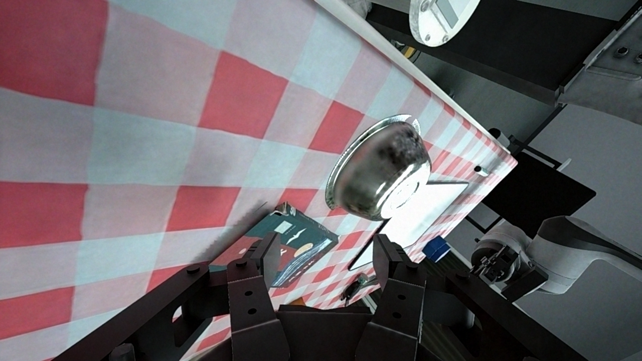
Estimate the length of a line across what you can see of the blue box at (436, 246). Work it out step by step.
Real span ≈ 8.7 cm
Edges: (427, 257), (444, 239)
Span in the image = √((444 − 427)² + (257 − 239)²) = 25 px
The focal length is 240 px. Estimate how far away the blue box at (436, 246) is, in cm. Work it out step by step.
Depth = focal length × real span ÷ span in the image = 240 × 8.7 ÷ 25 = 83.5 cm
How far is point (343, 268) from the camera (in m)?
0.464
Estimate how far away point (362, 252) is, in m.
0.442
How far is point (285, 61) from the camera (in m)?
0.133
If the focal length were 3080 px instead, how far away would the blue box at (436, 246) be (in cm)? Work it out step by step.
Depth = focal length × real span ÷ span in the image = 3080 × 8.7 ÷ 25 = 1071.8 cm
